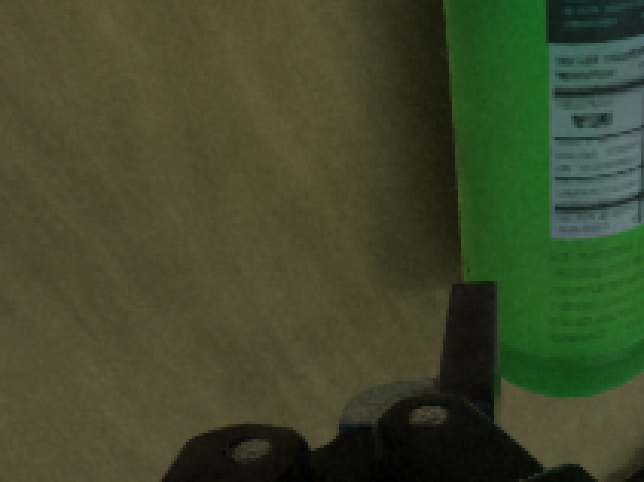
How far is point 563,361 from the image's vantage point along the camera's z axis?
30.3 centimetres

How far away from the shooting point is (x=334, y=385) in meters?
0.39

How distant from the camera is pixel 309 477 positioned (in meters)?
0.12

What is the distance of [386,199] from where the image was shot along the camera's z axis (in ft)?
1.11

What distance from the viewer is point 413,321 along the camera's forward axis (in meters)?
0.37

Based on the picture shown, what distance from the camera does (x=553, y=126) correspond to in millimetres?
254

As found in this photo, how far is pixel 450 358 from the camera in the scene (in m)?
0.14
